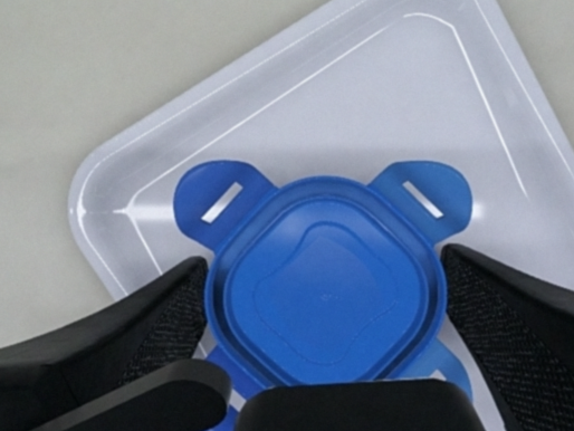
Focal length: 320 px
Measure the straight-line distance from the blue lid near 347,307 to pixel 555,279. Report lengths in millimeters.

About 99 millimetres

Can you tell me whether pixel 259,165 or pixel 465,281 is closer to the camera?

Pixel 465,281

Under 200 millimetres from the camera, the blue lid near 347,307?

Yep

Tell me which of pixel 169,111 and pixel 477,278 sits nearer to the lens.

Pixel 477,278

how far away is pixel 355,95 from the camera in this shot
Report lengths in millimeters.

About 135 millimetres

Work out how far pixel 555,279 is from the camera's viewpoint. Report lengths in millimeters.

About 131 millimetres

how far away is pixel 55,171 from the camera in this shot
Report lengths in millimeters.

About 150 millimetres

